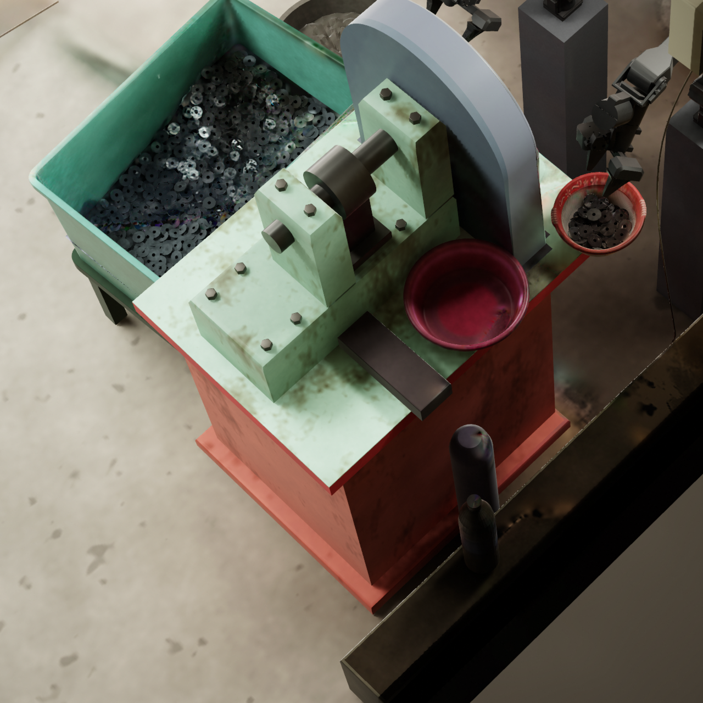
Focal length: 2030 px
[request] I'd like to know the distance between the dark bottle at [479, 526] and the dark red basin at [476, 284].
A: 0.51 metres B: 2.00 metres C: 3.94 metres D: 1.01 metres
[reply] A
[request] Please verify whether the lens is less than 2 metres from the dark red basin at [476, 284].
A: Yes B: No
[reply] B
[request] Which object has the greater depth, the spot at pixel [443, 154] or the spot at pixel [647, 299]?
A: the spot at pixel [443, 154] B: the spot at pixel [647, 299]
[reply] B
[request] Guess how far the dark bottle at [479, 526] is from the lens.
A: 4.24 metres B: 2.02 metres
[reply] A
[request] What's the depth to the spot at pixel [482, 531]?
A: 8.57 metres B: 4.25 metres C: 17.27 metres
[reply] B
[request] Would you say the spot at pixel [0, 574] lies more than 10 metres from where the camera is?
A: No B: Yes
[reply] A
